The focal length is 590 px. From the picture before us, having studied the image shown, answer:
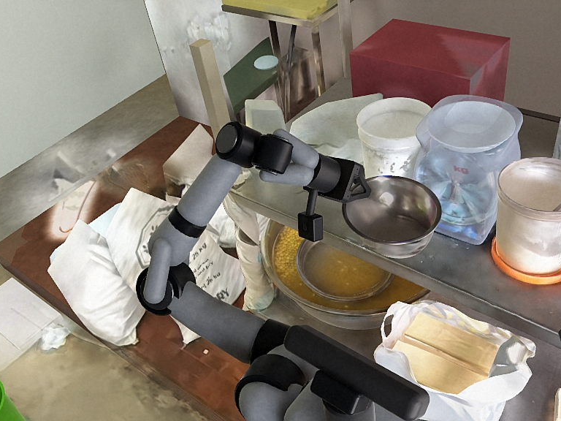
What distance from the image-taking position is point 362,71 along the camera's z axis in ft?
4.375

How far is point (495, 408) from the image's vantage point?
124.3 cm

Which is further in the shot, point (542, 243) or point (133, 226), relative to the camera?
point (133, 226)

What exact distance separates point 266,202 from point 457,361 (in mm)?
541

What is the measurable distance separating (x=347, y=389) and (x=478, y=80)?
79.3 centimetres

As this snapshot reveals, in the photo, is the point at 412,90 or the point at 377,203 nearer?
the point at 377,203

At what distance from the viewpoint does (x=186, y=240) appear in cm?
97.5

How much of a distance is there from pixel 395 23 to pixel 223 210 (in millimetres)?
1373

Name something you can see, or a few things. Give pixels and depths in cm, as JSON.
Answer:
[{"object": "steel mixing bowl", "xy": [388, 212], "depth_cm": 104.7}, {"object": "white sack", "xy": [93, 293], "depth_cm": 233.5}]

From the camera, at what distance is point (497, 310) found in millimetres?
984

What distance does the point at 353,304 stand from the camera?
1.443 metres

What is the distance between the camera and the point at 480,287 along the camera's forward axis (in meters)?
1.011

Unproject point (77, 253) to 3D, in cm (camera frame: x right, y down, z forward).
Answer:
(-78.9, 16.9, 226.8)

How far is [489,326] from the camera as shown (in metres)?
1.305

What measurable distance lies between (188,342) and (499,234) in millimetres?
1661

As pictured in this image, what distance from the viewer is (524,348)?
118.0cm

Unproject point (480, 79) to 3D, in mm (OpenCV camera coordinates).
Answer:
(408, -268, 1209)

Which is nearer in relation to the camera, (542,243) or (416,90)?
(542,243)
